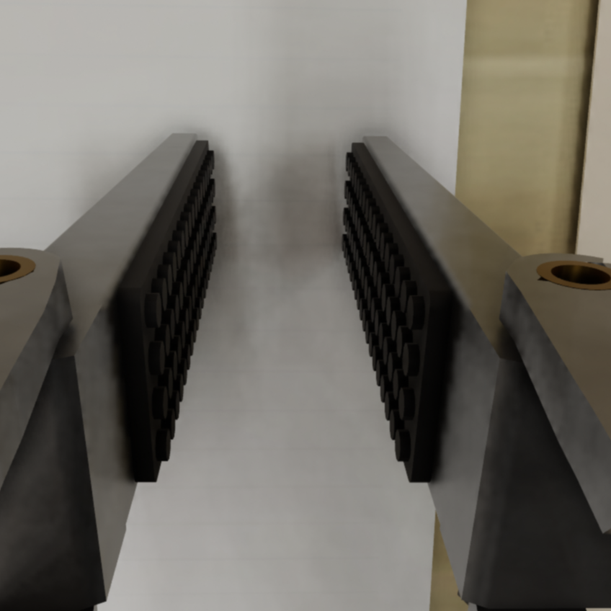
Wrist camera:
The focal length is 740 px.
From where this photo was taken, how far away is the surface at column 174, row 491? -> 6.2 in
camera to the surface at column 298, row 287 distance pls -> 6.0 in
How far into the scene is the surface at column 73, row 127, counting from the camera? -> 5.7 in
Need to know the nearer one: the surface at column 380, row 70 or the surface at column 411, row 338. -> the surface at column 411, row 338
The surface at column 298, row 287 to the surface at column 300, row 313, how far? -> 0.2 in
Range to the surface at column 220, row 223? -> 5.9 in
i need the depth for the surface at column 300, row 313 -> 6.0 in
